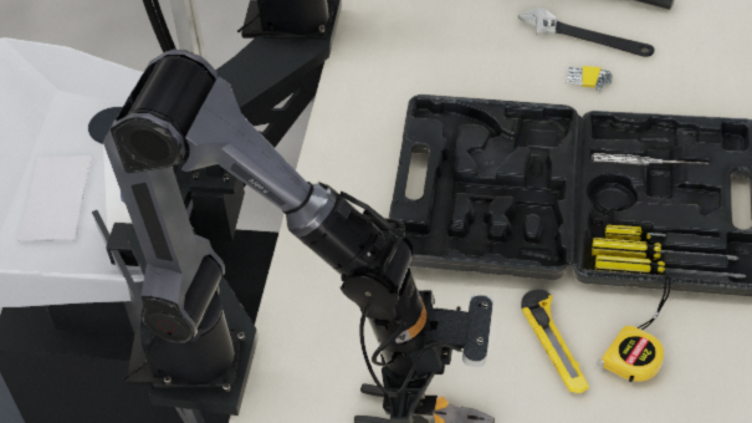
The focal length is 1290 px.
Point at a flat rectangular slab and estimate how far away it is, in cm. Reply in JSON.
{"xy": [68, 182], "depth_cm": 174.6}
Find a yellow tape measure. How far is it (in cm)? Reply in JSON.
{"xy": [643, 363], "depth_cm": 141.7}
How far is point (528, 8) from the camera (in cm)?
182.6
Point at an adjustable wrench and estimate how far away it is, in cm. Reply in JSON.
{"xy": [537, 20], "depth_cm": 179.3}
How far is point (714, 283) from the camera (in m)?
1.47
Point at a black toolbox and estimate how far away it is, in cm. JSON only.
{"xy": [497, 166], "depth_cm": 161.9}
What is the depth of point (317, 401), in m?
1.46
